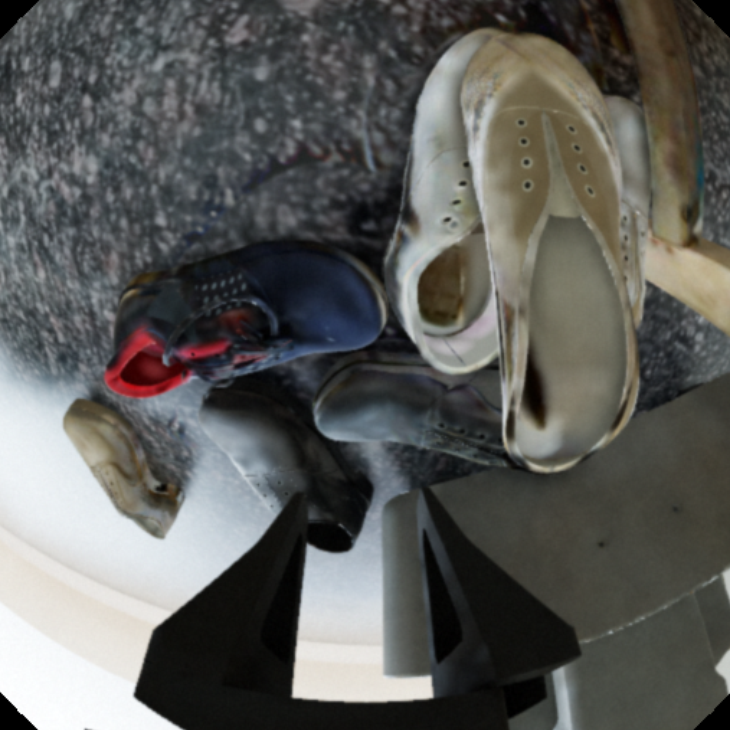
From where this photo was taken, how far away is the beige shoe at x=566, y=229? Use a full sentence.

In camera coordinates, the beige shoe at x=566, y=229 has a depth of 0.148m.

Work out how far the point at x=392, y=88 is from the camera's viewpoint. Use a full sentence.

The point at x=392, y=88 sits 0.170m from the camera.

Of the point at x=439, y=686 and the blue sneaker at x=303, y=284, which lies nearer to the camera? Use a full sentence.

Out of the point at x=439, y=686 and the blue sneaker at x=303, y=284, closest to the camera is the point at x=439, y=686.

